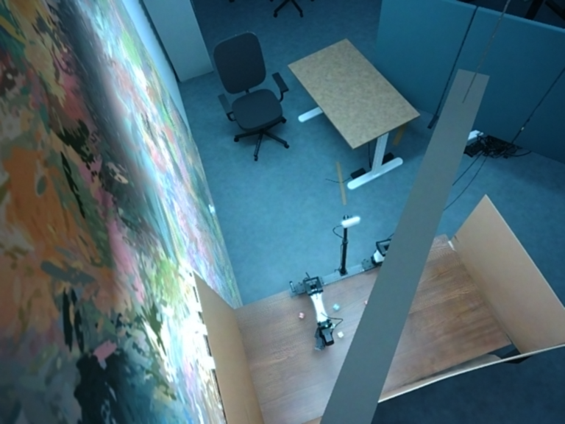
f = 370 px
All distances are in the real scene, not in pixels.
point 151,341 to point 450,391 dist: 2.64 m
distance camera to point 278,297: 2.59 m
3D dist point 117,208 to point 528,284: 2.02 m
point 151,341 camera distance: 1.09 m
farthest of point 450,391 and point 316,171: point 316,171
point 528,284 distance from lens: 1.94 m
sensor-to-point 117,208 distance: 1.19 m
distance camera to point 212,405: 1.45 m
